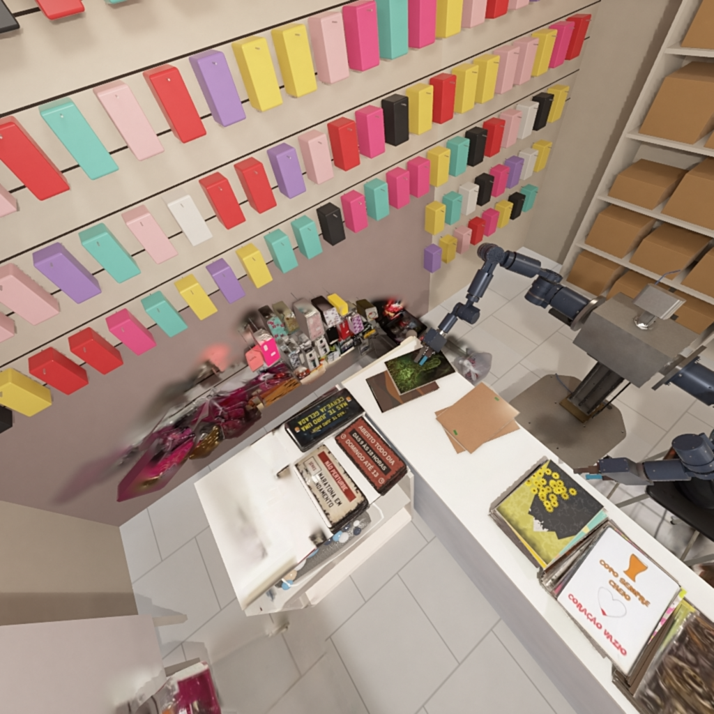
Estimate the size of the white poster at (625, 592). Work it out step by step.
Actual size ≈ 28.8 cm
Opposite edges: (589, 635), (652, 562)
Size in the image = √((652 - 589)² + (635 - 562)²) = 96 px
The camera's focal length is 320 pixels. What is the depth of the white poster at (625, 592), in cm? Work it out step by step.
Distance from the camera = focal length × actual size / size in the image = 320 × 28.8 / 96 = 96.0 cm
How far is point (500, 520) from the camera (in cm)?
114.0
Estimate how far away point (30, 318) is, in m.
1.182
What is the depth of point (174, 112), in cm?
107.6
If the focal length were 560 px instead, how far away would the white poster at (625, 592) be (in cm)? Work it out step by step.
Distance from the camera = focal length × actual size / size in the image = 560 × 28.8 / 96 = 168.0 cm
